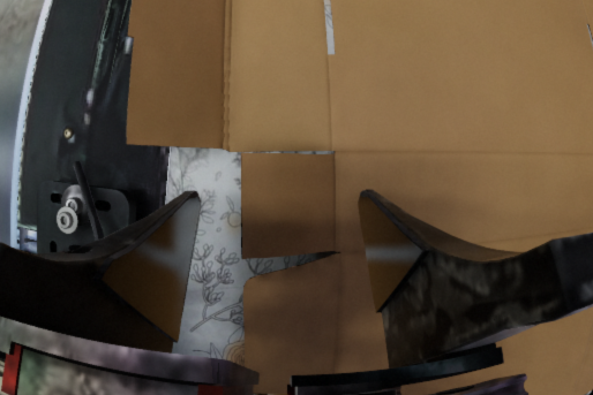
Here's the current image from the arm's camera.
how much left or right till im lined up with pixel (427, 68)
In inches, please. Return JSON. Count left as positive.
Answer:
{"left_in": -3.8}
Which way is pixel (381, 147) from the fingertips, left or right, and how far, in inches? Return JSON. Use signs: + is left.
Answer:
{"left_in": -2.5}
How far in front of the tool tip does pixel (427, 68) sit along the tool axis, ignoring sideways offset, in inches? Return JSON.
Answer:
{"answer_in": 3.5}
